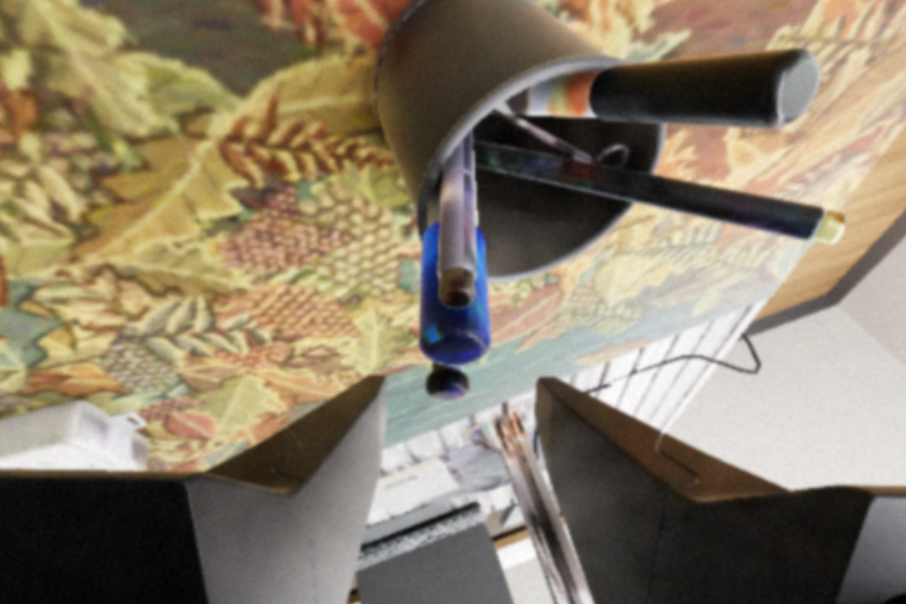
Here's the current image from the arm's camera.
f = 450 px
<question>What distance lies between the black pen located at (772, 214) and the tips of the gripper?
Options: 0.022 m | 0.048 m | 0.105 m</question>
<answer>0.105 m</answer>
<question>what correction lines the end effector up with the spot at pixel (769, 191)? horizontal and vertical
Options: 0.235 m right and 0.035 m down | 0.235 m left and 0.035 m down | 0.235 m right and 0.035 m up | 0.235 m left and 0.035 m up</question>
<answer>0.235 m right and 0.035 m up</answer>
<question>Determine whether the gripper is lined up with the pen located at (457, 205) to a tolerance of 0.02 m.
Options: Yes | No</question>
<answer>No</answer>
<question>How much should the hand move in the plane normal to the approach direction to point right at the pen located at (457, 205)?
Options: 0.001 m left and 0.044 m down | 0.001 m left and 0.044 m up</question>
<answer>0.001 m left and 0.044 m up</answer>
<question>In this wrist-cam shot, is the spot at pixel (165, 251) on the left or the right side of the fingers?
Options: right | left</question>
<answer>left</answer>
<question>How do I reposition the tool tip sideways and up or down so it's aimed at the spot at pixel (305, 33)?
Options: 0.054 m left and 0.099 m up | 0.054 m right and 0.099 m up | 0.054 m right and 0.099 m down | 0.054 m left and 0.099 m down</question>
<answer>0.054 m left and 0.099 m up</answer>
